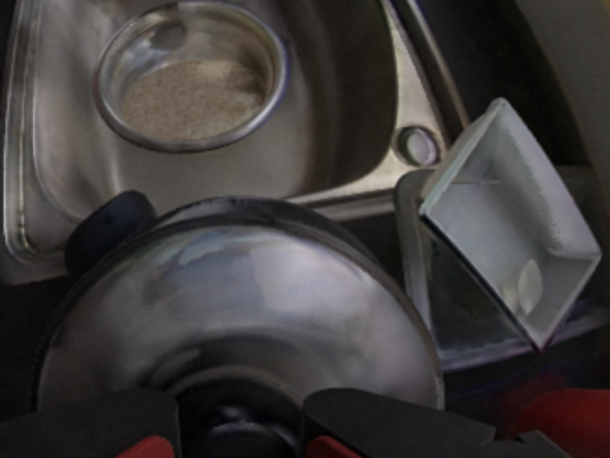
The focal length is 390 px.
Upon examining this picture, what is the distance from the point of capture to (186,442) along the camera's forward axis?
12.5 cm

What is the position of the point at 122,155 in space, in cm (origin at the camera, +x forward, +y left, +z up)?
(44.7, 22.7, 9.5)

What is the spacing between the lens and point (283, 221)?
0.167 m

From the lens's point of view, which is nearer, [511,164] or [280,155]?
[511,164]

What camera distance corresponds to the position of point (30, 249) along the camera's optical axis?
0.256m

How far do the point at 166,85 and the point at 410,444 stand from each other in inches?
18.90

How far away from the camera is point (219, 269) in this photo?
148 millimetres

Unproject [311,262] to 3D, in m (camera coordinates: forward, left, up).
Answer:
(0.157, -0.003, -0.013)

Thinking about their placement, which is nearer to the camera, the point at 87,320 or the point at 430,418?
the point at 430,418

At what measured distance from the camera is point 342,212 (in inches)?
11.28

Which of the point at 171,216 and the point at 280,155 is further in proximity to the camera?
the point at 280,155

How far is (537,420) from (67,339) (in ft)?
1.035

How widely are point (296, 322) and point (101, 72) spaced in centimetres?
38.5

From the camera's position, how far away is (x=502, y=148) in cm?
23.5

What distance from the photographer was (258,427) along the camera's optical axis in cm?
11.4

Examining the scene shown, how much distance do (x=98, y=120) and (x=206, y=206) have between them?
32.4 centimetres

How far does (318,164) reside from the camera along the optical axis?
0.475 meters
